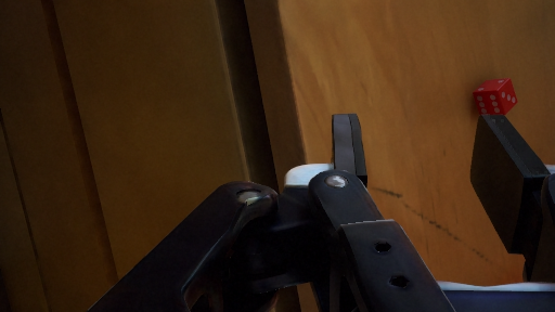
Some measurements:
### Would the hand remain short of the red dice following a 33 cm forward move along its axis? True or false?
False

### wrist view, how much up or down to line the jaws with the surface at (63, 160)? Roughly is fine.
15 cm down

### left shift needed to align gripper with the red dice? True or false?
False

### Okay so which is closer to the fingers, the surface at (110, 82) or the surface at (121, 235)?
The surface at (110, 82)

### How much reach is still needed along the approach axis to get level with the surface at (63, 160)? Roughly is fine.
27 cm

### Tell me whether the surface at (63, 160) sits left of the fingers. True or false?
True

